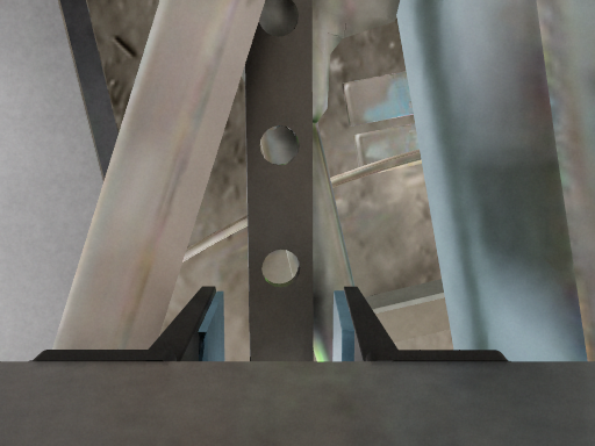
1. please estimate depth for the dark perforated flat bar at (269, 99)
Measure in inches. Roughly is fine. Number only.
8
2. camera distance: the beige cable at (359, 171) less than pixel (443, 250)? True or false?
false
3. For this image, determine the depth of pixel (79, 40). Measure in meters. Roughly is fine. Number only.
0.67
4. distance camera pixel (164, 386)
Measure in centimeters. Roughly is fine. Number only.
11
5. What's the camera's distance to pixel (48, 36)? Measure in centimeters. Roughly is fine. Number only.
52
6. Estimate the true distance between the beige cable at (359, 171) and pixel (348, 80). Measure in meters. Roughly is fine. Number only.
0.24
